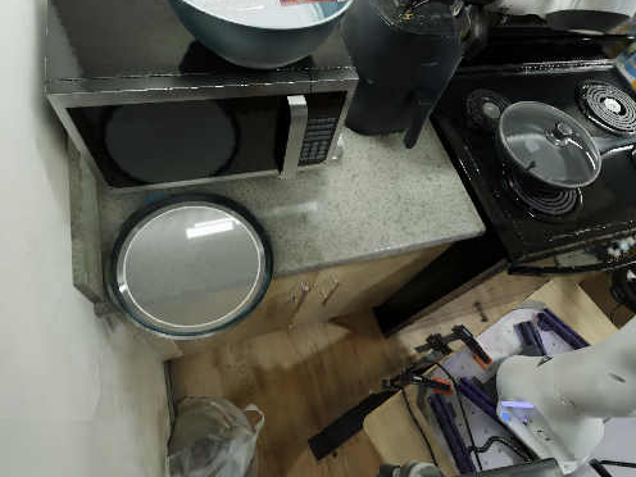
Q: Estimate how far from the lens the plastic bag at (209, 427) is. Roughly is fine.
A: That's 102 cm.
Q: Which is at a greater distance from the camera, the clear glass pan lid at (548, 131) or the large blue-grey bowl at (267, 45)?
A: The clear glass pan lid is the more distant one.
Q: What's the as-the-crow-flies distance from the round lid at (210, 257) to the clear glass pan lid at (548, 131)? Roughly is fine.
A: Approximately 83 cm.
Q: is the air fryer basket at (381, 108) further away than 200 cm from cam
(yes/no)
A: No
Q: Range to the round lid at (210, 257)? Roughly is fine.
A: 75 cm or so.
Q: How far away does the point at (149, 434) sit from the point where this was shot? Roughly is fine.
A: The depth is 92 cm.
